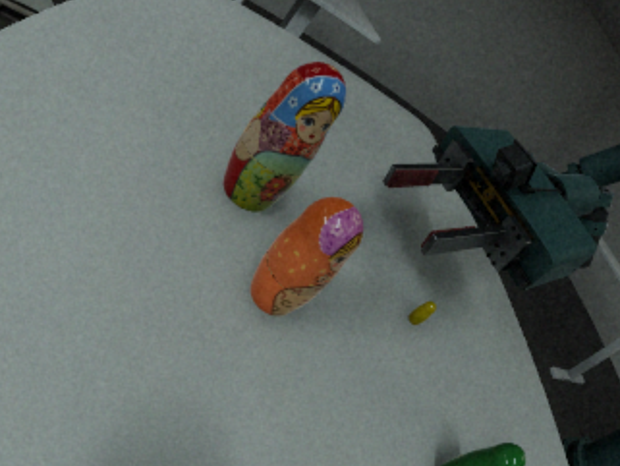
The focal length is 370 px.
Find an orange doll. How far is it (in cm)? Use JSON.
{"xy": [337, 231], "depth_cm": 19.0}
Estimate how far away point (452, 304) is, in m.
0.391
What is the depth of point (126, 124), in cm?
25.3
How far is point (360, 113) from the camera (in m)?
0.625
